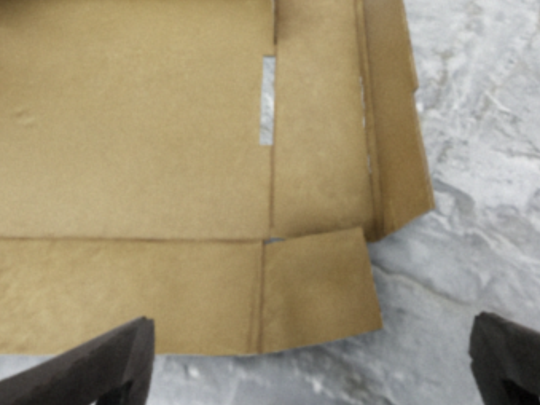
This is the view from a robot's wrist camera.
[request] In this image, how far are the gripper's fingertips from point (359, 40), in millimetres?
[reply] roughly 175 mm
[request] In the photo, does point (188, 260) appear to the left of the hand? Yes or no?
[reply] yes
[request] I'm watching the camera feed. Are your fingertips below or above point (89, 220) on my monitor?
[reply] Below.
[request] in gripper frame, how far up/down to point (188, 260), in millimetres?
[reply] 13 mm down.
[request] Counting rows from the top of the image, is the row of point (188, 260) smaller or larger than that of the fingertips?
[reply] Smaller.
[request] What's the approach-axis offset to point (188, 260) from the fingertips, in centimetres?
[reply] About 6.7 cm.
